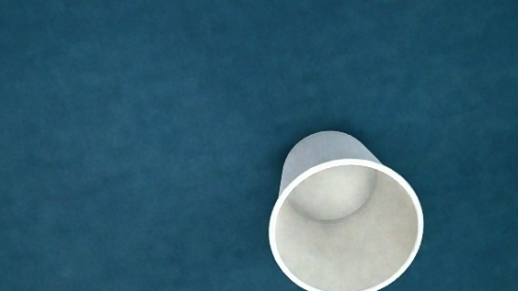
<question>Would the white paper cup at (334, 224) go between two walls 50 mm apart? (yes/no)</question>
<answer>no</answer>
